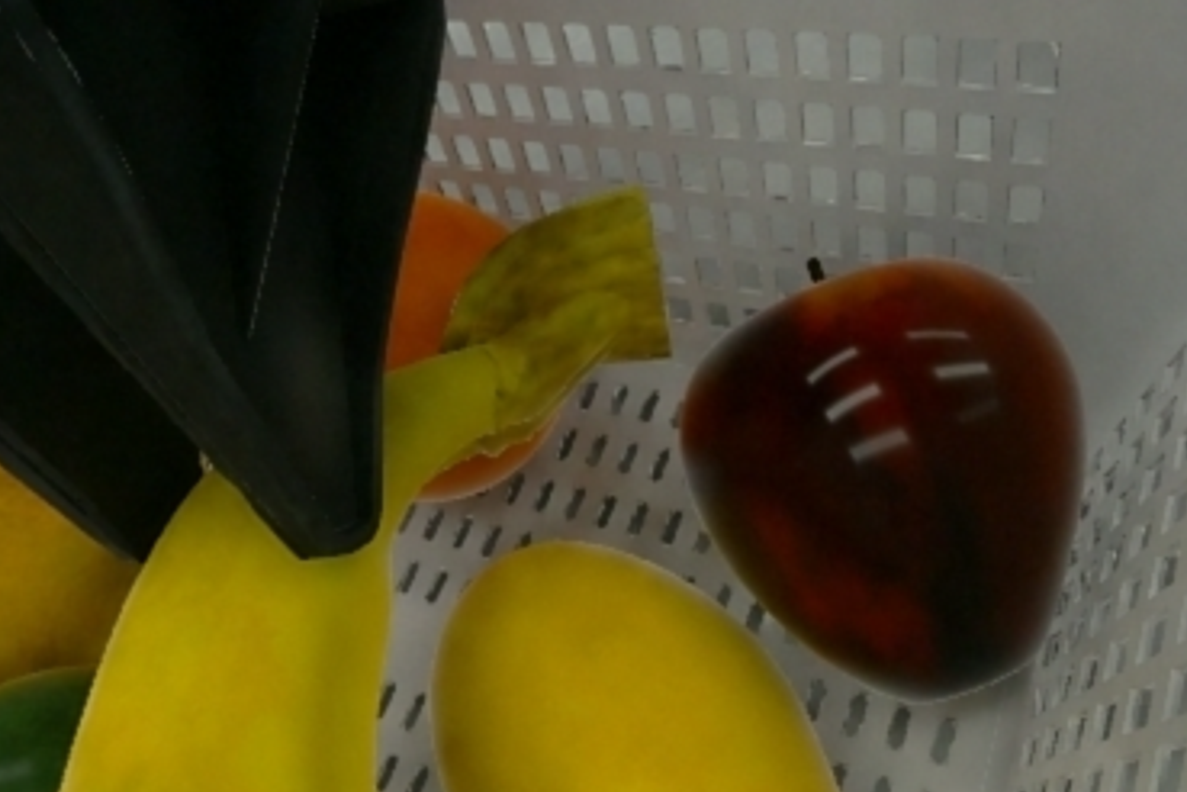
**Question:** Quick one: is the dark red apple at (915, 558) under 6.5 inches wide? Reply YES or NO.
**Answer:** YES.

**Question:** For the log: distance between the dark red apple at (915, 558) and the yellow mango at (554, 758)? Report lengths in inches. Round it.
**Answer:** 3

